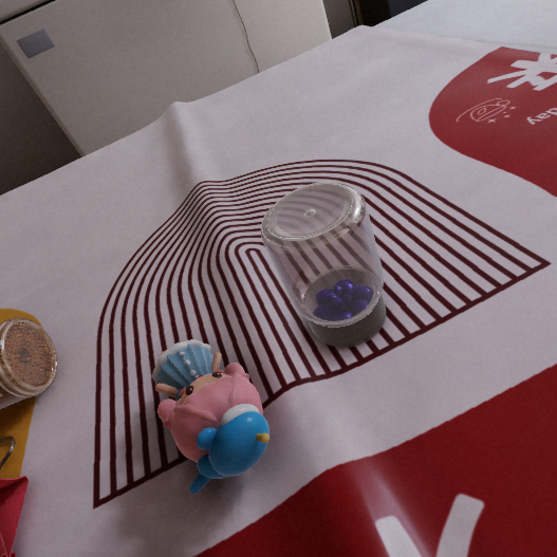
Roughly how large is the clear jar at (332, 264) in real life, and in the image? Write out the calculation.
True size ≈ 5.8 cm
Endpoints: (299, 188), (357, 321)
Apparent size = √((357 − 299)² + (321 − 188)²) = 145 px
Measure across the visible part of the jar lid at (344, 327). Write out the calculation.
True size ≈ 3.1 cm
Endpoints: (317, 337), (385, 314)
Apparent size = √((385 − 317)² + (337 − 314)²) = 72 px
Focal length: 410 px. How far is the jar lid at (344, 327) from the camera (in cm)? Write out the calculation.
Distance = focal length × true size / apparent size = 410 × 3.1 / 72 = 17.7 cm
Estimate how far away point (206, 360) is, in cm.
17.7
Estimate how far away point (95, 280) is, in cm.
29.4
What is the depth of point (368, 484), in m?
0.13
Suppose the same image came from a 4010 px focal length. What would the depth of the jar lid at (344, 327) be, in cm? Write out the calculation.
Distance = focal length × true size / apparent size = 4010 × 3.1 / 72 = 172.7 cm
